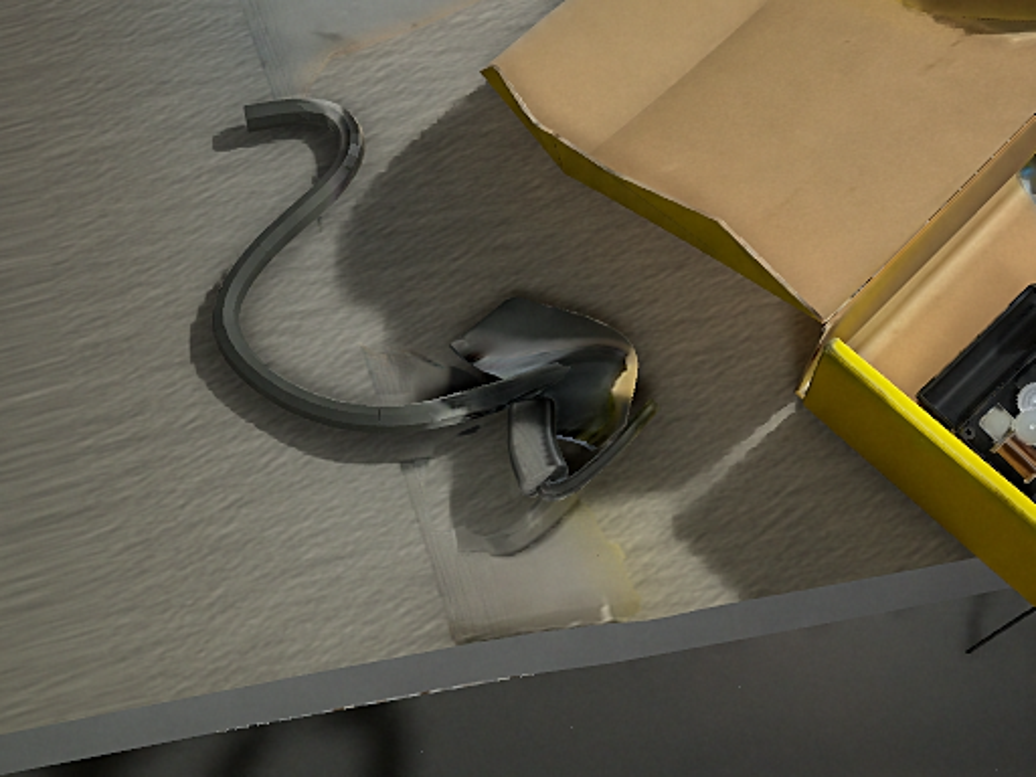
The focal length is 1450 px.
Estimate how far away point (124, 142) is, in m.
0.56
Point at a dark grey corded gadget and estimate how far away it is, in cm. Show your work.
Location: (569, 417)
Edges: (508, 412), (634, 350)
Span in the image = √((634 - 508)² + (412 - 350)²) = 140 px
Actual span ≈ 5.1 cm
Depth = focal length · actual span / span in the image = 1450 · 5.1 / 140 = 52.8 cm
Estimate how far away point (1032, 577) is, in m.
0.48
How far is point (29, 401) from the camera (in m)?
0.52
